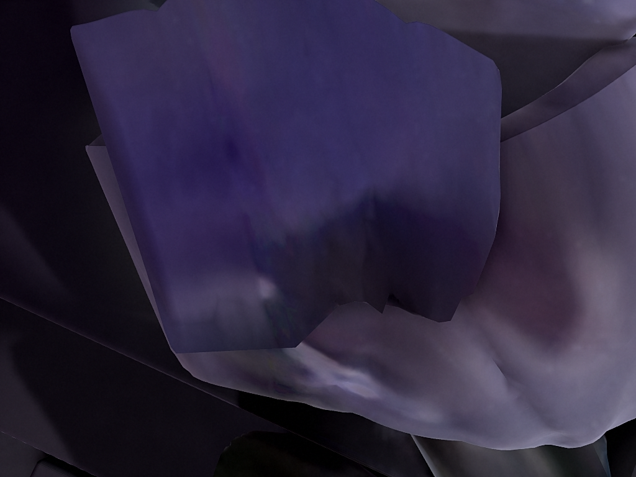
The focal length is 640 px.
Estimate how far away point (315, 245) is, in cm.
19.8
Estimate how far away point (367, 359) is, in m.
0.234
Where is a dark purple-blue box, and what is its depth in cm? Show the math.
Location: (266, 100)
Edges: (116, 179), (499, 160)
Size in the image = √((499 - 116)² + (179 - 160)²) = 383 px
Actual size ≈ 11.3 cm
Distance from the camera = focal length × actual size / size in the image = 640 × 11.3 / 383 = 18.9 cm
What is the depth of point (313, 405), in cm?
27.5
